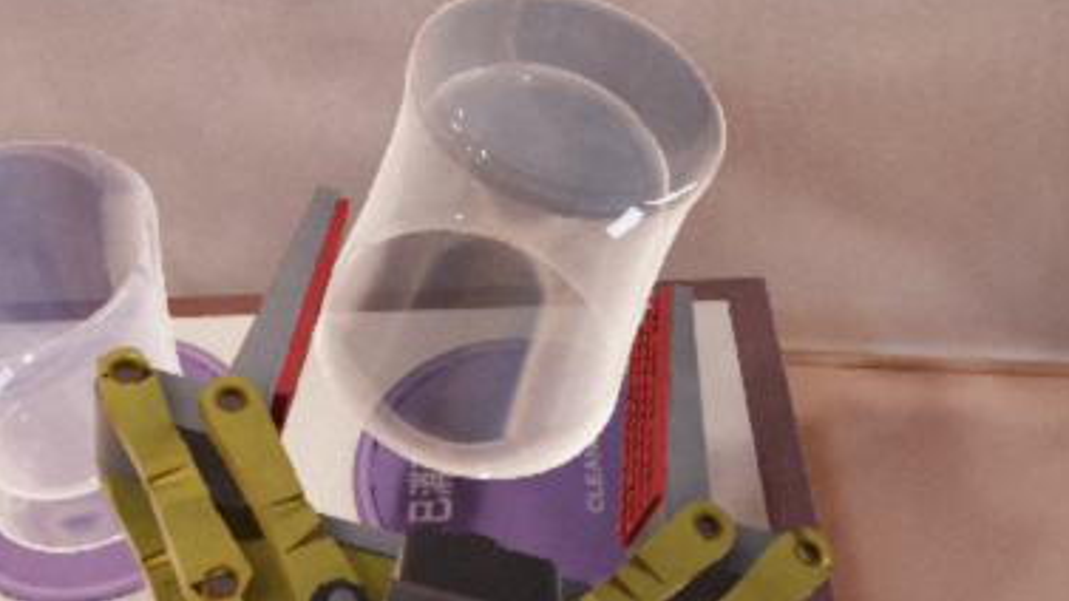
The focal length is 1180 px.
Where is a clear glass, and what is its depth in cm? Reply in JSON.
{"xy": [514, 250], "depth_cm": 21.5}
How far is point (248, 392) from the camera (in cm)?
21.6
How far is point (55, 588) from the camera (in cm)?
30.2
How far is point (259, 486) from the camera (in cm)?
20.3
